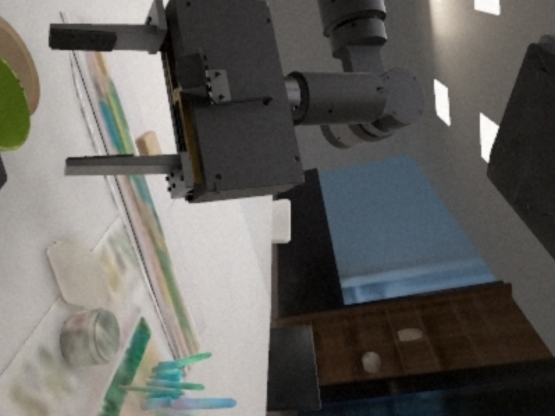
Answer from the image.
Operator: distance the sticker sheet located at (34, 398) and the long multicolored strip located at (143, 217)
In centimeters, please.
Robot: 33cm
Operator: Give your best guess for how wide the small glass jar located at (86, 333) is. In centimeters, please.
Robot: 6cm
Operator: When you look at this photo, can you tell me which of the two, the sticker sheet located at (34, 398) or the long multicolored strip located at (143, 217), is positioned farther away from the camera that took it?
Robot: The long multicolored strip
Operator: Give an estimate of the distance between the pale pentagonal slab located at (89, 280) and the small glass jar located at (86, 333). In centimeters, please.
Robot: 8cm
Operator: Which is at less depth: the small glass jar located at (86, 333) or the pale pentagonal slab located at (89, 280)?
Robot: The small glass jar
